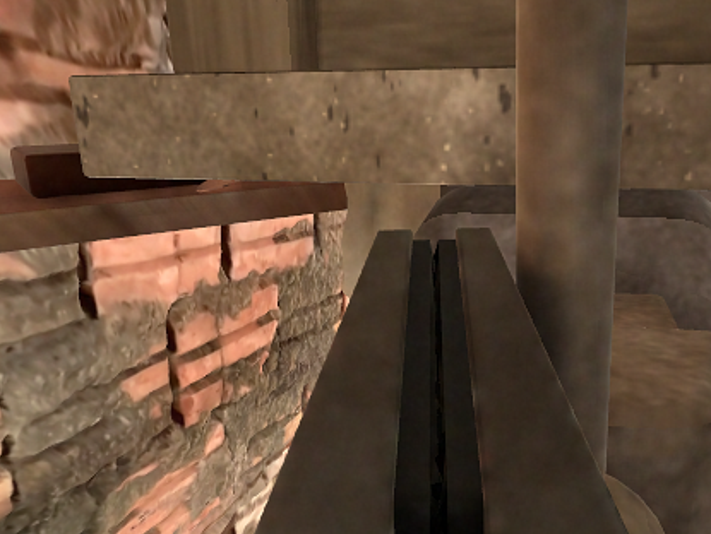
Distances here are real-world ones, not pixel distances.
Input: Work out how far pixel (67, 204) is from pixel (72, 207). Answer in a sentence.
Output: The distance separating pixel (67, 204) and pixel (72, 207) is roughly 0.007 m.
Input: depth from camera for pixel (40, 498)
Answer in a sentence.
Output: From the lens, pixel (40, 498) is about 0.602 m away.
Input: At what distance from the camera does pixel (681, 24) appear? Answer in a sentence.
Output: Pixel (681, 24) is at a depth of 0.192 m.
